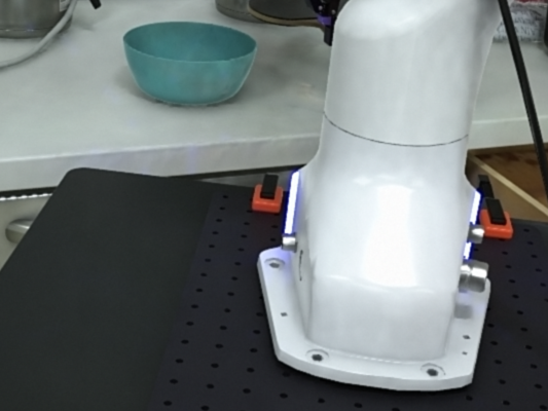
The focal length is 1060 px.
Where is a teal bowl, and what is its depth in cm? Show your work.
Pixel: (166, 52)
Edge pixels: (127, 63), (252, 63)
Span in pixels = 252 − 127 = 125 px
Real span ≈ 15.5 cm
Distance from the camera = focal length × real span / span in pixels = 1060 × 15.5 / 125 = 131.4 cm
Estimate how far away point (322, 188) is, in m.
0.787
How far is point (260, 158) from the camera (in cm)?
125.5
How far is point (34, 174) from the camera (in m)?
1.168
